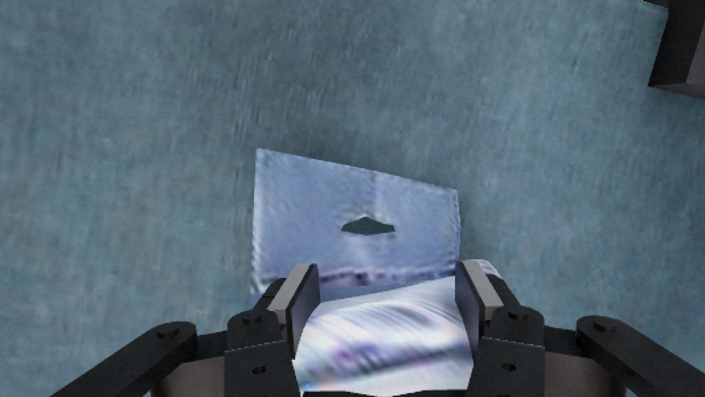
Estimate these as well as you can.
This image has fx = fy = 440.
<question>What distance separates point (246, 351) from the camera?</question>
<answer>roughly 3.4 inches</answer>
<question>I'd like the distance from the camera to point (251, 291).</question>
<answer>roughly 6.0 inches</answer>
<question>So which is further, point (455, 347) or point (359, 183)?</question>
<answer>point (359, 183)</answer>
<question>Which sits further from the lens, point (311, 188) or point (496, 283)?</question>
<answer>point (311, 188)</answer>
